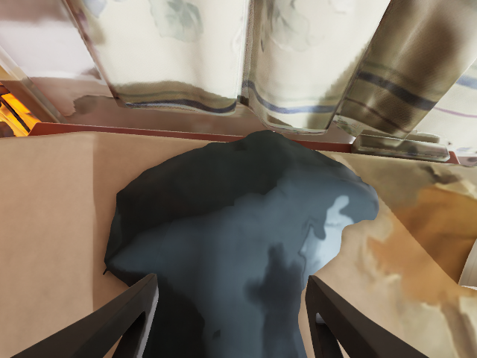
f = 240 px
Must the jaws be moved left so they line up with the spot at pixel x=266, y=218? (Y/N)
N.

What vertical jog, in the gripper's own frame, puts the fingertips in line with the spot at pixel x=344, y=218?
61 millimetres down.

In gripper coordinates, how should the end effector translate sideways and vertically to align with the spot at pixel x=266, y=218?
27 millimetres to the right; 31 millimetres down.

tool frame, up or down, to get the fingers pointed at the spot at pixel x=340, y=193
Down.

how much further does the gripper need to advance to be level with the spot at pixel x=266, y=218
About 113 millimetres.

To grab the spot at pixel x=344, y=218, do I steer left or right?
Right.

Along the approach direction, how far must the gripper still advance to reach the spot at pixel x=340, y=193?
About 166 millimetres.

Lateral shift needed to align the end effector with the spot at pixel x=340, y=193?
115 millimetres to the right.

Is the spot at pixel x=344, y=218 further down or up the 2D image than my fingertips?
Up.

